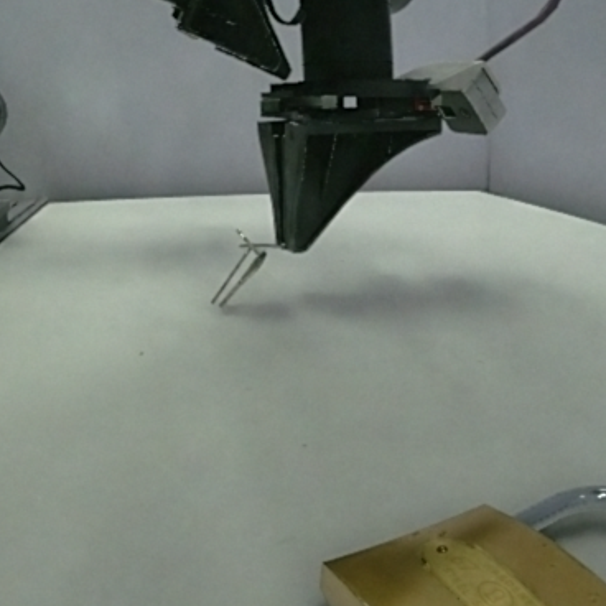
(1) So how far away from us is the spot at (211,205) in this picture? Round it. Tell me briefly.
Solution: I'd estimate 73 centimetres.
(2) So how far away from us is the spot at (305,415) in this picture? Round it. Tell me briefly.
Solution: I'd estimate 22 centimetres.
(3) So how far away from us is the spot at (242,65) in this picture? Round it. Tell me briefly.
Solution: I'd estimate 80 centimetres.
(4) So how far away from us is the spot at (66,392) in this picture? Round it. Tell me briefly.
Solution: I'd estimate 22 centimetres.
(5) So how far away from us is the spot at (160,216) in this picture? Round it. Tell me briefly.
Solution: I'd estimate 64 centimetres.
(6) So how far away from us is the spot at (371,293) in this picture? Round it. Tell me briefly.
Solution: I'd estimate 37 centimetres.
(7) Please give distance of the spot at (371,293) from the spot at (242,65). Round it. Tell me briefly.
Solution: I'd say 58 centimetres.
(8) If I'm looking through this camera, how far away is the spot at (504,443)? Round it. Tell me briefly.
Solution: Roughly 20 centimetres.
